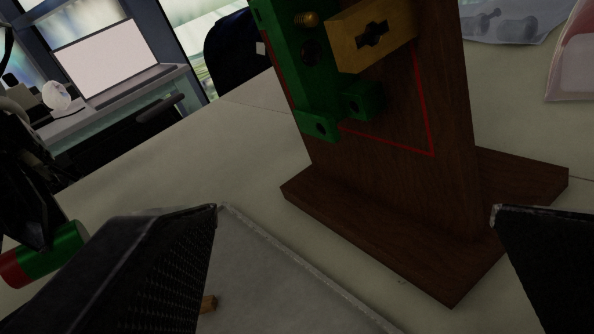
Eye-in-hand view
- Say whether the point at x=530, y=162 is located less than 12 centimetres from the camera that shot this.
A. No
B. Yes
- A. No
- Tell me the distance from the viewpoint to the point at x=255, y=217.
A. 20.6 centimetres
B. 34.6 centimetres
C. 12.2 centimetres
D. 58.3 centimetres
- B. 34.6 centimetres
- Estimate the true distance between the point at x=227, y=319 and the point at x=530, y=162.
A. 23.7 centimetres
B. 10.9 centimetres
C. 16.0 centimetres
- A. 23.7 centimetres
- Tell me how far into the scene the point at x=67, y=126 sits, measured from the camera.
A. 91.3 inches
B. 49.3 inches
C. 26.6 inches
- B. 49.3 inches
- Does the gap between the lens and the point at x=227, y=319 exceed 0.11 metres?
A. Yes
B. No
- A. Yes
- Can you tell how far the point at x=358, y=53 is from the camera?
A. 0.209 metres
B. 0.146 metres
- B. 0.146 metres
